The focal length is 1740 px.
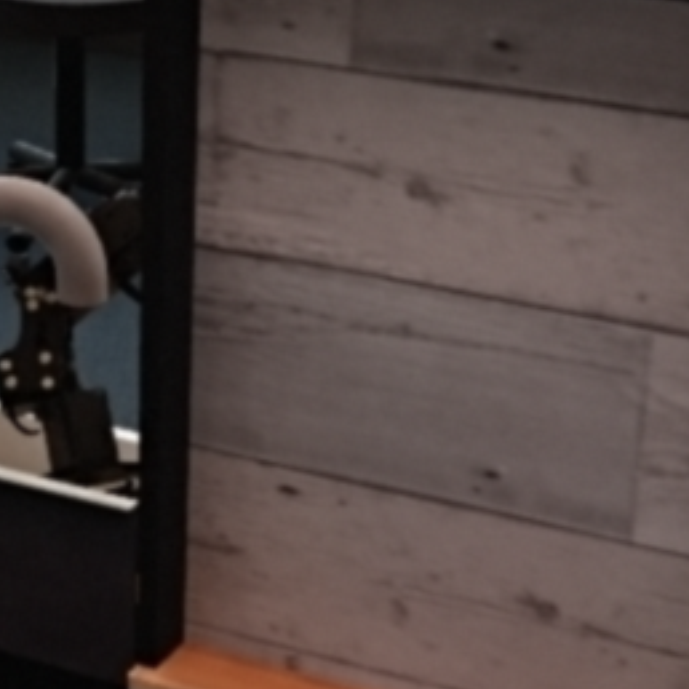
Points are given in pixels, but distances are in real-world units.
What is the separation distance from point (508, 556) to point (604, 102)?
239mm

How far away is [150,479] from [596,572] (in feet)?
0.77

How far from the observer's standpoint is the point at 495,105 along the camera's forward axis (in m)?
0.80

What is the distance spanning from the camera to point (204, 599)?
960 mm

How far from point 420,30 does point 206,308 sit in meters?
0.19

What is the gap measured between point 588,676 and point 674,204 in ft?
0.83

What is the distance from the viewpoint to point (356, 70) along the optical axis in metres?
0.82

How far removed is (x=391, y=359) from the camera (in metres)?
0.87

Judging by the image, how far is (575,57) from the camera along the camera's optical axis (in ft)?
2.56

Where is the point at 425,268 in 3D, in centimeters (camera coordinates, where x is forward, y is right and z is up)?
(84.3, 4.0, 3.7)

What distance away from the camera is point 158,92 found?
0.83 meters

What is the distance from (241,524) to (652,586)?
0.23 metres

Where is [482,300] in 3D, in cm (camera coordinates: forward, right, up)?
(83.6, 6.6, 2.1)

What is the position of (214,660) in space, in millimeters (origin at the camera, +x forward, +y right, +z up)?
(959, -71, -173)

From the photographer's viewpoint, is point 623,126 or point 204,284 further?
point 204,284

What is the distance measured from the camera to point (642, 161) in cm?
78.2

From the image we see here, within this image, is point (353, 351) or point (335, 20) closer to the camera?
point (335, 20)

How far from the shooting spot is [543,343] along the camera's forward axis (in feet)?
2.72

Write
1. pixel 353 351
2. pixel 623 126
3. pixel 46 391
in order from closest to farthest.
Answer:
1. pixel 623 126
2. pixel 353 351
3. pixel 46 391

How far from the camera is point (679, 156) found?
2.541 ft

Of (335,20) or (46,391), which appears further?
(46,391)

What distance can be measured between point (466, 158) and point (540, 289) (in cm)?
7.1

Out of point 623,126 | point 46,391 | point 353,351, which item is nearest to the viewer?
point 623,126
